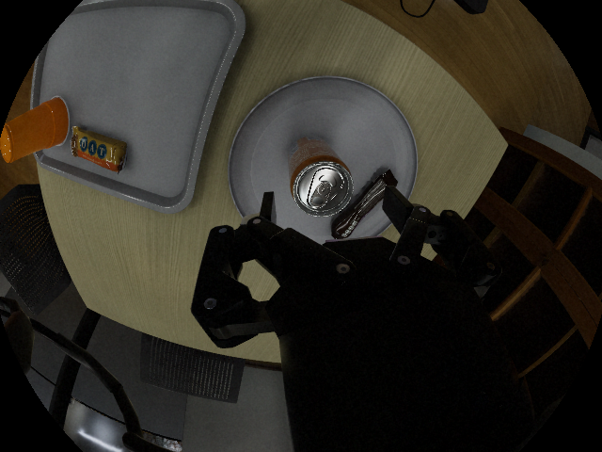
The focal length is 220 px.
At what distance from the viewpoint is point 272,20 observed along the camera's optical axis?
16.7cm

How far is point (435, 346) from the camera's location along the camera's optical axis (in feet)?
0.108

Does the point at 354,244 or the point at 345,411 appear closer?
the point at 345,411

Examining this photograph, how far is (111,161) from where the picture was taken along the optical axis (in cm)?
21.0

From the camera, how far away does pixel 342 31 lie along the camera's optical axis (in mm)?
180

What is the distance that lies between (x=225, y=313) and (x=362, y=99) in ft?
0.875

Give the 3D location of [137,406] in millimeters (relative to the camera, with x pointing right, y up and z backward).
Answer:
(-1059, -1169, -754)

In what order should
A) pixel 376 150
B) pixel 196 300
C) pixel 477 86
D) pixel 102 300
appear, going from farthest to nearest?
pixel 477 86, pixel 102 300, pixel 376 150, pixel 196 300

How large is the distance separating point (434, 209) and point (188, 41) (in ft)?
1.488

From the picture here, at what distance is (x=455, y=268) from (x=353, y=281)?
0.075 m

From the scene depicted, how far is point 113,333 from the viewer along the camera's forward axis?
1021mm

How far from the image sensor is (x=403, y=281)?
77 millimetres

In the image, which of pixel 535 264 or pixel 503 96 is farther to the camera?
pixel 503 96

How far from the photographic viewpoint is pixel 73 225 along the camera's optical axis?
0.936 feet

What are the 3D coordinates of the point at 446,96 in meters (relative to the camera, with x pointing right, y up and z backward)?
(0.212, 0.189, -0.225)

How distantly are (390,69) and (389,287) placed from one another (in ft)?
0.890

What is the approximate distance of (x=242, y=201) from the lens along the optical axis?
293mm

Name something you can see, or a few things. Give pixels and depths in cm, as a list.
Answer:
- gray chair (64, 284): 46.5 cm
- dark wrapped snack bar (343, 226): 31.1 cm
- orange yellow snack bar (117, 152): 20.8 cm
- orange soda can (328, 185): 18.4 cm
